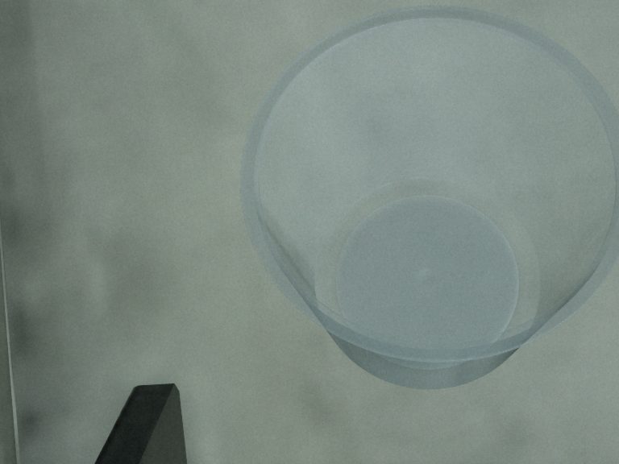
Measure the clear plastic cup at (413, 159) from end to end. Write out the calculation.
Real size: about 6.9 cm
Opposite edges: (304, 50), (571, 317)
Size in the image = sqrt((571 - 304)^2 + (317 - 50)^2) = 378 px
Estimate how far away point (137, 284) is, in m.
0.196
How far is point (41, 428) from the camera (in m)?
0.183
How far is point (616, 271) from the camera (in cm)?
19.4
